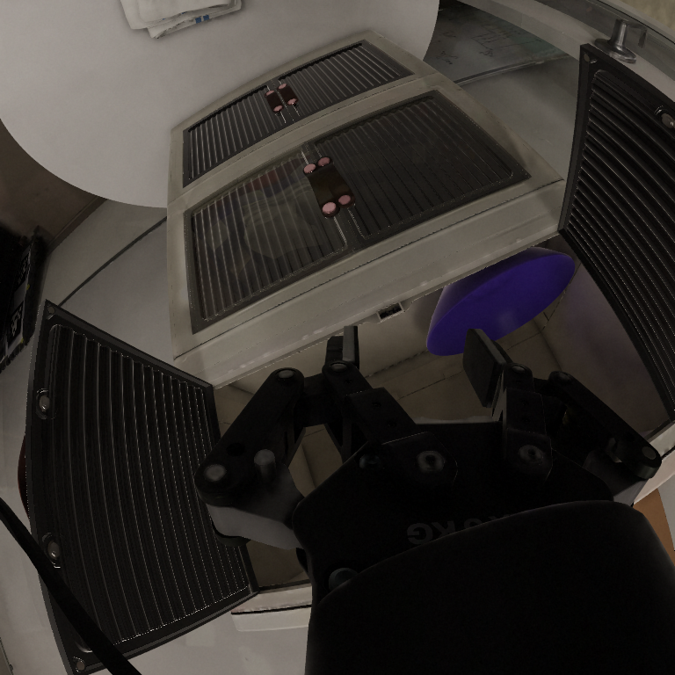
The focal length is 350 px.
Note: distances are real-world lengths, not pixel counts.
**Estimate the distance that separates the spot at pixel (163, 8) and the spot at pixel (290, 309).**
55 cm

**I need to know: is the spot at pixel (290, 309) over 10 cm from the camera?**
yes

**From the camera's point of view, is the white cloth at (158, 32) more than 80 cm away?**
no

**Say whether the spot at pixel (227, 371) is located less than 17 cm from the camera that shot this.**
no

